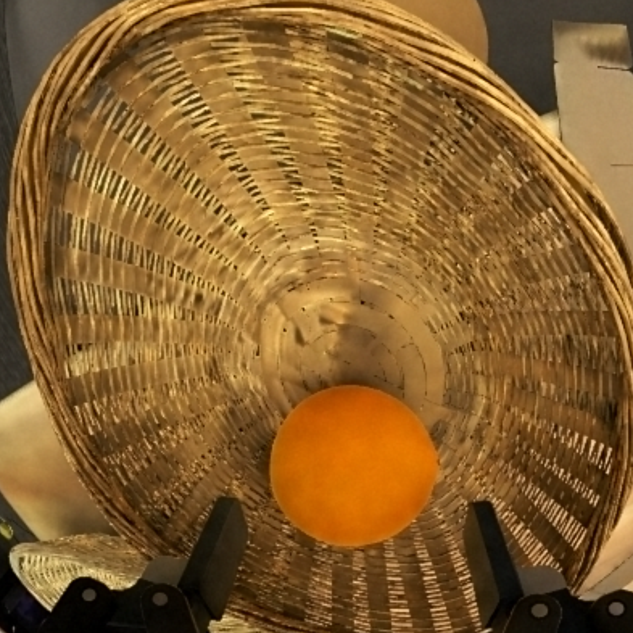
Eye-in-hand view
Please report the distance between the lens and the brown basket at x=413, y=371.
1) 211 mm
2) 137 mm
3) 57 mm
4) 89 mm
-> 2)
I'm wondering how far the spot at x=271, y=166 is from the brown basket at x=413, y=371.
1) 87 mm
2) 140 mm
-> 1)
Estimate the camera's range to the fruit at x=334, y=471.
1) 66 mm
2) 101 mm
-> 2)
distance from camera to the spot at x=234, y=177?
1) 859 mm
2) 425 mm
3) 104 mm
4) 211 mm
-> 3)
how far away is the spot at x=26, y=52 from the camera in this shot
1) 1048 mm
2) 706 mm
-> 1)
